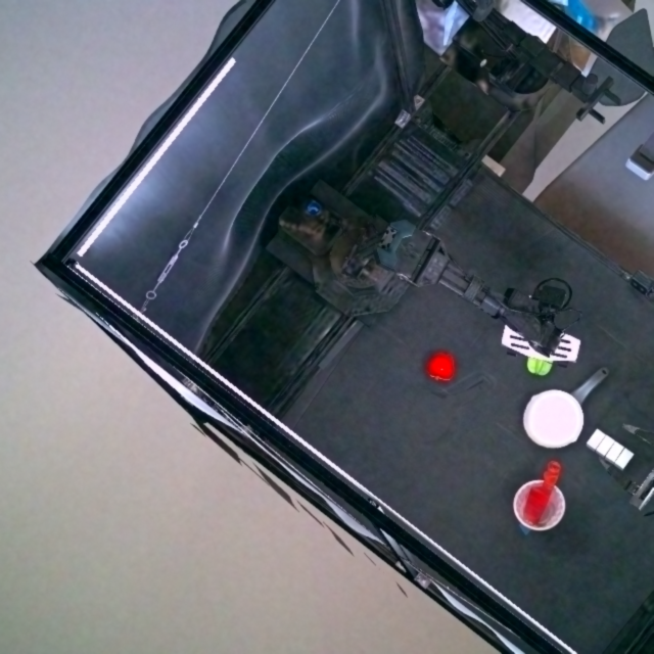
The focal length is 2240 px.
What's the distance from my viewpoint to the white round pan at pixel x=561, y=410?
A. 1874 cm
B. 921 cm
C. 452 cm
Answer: C. 452 cm
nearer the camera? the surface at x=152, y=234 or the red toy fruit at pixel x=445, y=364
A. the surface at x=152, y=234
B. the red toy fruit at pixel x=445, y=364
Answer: A. the surface at x=152, y=234
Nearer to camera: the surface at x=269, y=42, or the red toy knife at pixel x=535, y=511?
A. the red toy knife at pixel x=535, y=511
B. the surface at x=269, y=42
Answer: B. the surface at x=269, y=42
